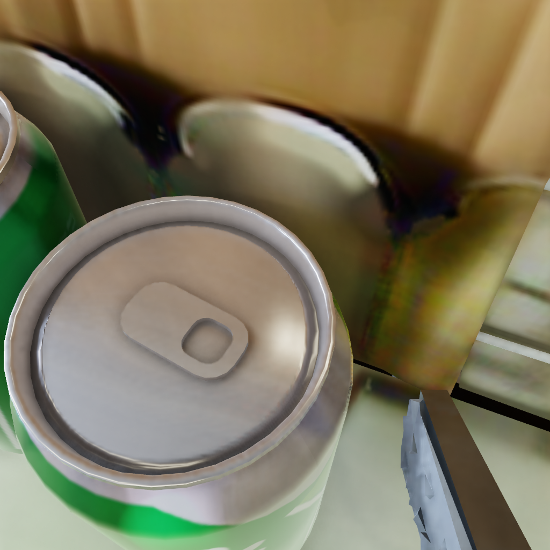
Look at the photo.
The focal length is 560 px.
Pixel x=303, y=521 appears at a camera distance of 12.6 centimetres.
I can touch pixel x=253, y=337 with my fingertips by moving 1.1 centimetres to the right, 1.5 centimetres up and 0.6 centimetres forward.
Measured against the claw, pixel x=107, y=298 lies left.
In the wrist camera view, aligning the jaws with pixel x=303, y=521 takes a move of 2.1 centimetres to the right and 4.0 centimetres down.
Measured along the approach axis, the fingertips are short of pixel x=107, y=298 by 1.3 centimetres.
